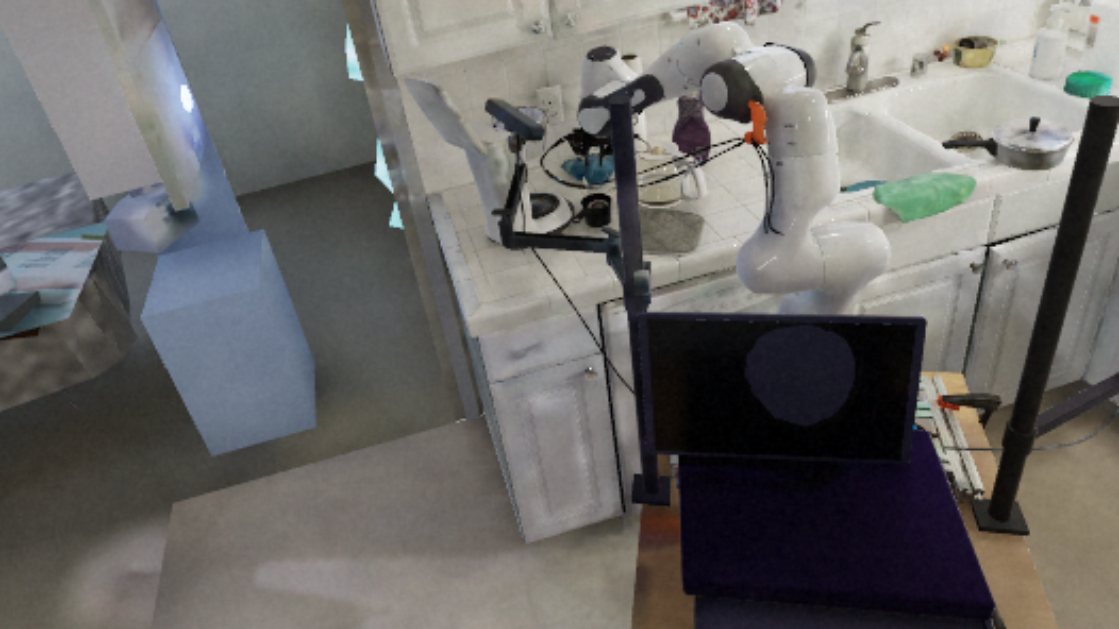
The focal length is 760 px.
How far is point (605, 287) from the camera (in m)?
1.742
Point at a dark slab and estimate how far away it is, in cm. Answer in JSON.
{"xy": [852, 468], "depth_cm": 113.2}
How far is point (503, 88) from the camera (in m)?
2.136
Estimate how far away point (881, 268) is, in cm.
129.8
